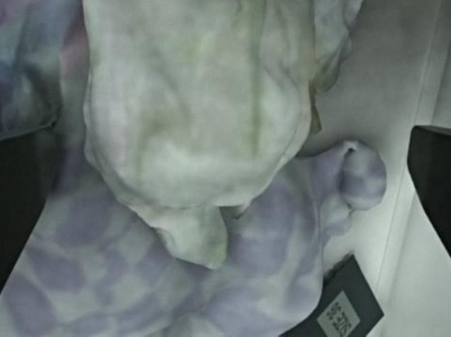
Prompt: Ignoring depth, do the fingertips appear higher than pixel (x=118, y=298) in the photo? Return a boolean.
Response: true

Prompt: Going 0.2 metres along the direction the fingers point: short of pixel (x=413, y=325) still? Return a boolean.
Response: false

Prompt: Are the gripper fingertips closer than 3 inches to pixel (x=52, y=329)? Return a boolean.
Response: false

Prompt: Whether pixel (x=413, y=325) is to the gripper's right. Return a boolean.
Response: true

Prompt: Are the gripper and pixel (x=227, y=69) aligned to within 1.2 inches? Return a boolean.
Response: true

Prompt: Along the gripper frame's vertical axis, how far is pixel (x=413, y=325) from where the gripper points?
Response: 0.176 metres down

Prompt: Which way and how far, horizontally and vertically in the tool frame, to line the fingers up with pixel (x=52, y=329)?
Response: 0.055 metres to the left, then 0.078 metres down

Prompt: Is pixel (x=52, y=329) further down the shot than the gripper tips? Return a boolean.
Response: true

